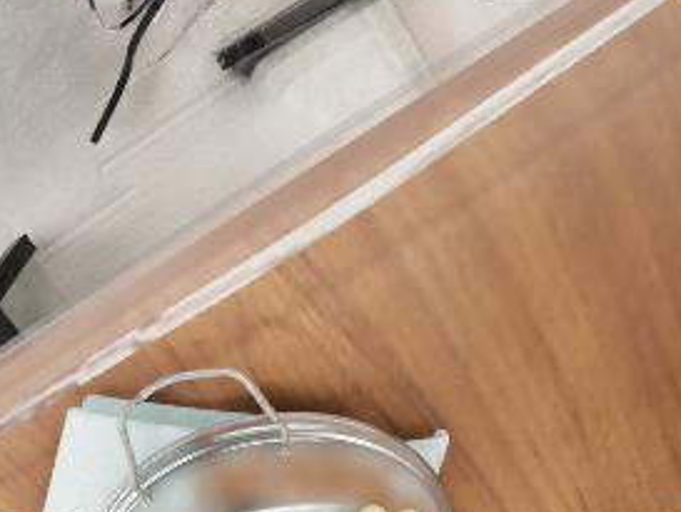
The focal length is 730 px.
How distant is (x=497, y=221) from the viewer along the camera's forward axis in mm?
173

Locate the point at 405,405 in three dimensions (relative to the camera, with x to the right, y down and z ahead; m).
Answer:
(0.017, 0.039, 0.188)

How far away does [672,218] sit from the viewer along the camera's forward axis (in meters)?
0.180

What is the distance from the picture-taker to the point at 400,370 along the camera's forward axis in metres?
0.184

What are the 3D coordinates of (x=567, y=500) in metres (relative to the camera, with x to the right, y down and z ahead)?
(0.070, 0.076, 0.210)

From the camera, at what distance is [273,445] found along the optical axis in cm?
16.4

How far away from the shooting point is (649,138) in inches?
6.74

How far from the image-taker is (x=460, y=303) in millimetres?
179

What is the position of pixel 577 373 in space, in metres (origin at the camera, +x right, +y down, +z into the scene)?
(0.065, 0.033, 0.193)

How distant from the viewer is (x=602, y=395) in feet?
0.647

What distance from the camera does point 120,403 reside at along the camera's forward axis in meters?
0.174

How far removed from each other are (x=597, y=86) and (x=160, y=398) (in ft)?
0.431

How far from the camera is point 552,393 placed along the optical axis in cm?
19.4

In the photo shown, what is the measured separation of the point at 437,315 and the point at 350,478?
0.151ft
